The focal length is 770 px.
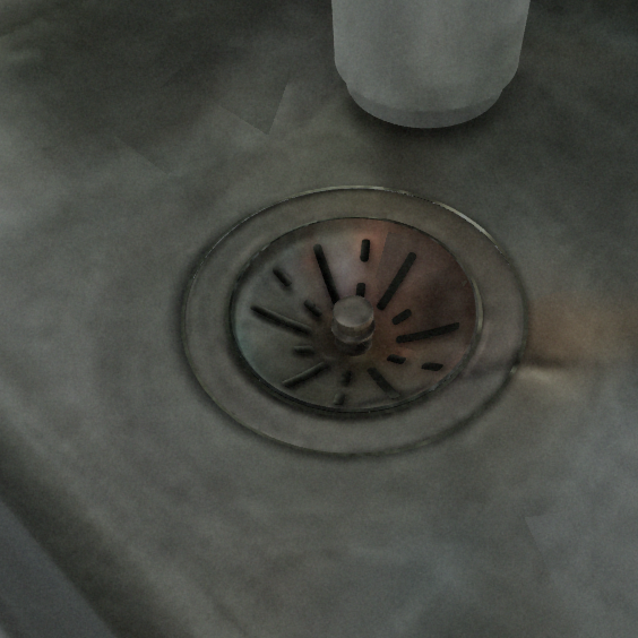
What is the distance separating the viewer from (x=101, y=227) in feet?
0.933

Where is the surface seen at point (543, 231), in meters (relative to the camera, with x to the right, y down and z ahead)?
(0.081, -0.032, 0.275)

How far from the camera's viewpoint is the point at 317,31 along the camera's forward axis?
1.181ft

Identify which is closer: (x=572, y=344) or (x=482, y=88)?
(x=572, y=344)

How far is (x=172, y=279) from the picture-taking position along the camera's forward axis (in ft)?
0.887

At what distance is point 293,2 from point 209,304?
190 mm

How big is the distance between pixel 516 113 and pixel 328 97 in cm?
7.9

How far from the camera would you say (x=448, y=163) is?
30.0 cm

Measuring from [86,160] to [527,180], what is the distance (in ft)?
0.570

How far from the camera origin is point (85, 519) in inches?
8.12

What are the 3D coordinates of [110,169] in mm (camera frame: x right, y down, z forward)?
(-83, -59, 305)

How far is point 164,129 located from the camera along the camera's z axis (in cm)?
31.9

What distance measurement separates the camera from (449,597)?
19.4 cm

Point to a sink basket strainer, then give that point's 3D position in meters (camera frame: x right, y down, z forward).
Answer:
(324, 298), at (0.002, -0.008, 0.285)

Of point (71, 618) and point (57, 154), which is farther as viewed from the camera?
point (57, 154)

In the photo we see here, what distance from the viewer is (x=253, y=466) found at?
0.729 feet

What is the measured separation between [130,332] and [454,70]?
150 millimetres

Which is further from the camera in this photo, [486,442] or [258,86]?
[258,86]
